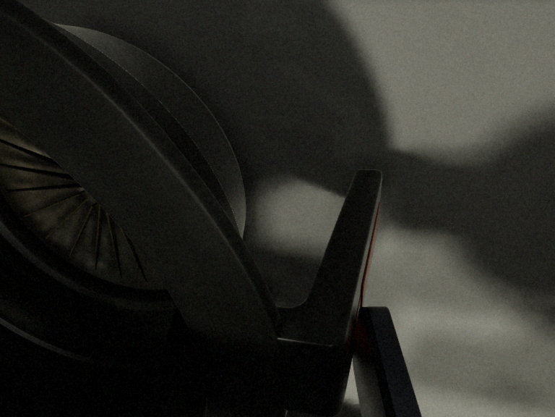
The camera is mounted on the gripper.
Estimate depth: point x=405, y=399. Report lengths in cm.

Approximately 6.9 centimetres

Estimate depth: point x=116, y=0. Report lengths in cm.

Approximately 14.4 centimetres

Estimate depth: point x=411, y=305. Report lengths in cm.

Approximately 18.1 centimetres

